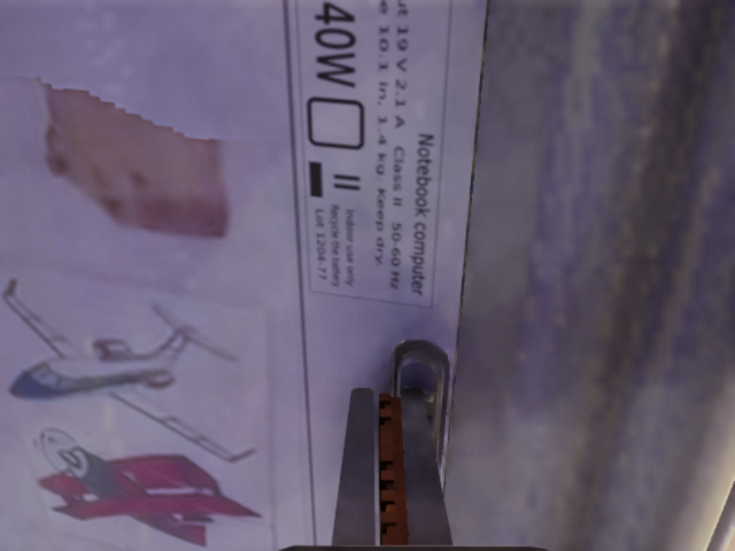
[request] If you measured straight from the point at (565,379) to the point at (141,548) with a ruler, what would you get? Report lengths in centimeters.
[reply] 12.2
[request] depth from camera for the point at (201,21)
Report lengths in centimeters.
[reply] 10.5
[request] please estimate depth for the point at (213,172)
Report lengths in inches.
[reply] 4.7
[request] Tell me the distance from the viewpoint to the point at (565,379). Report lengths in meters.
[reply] 0.118
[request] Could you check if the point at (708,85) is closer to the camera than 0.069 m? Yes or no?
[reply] No
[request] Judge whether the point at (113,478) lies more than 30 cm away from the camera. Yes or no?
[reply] No
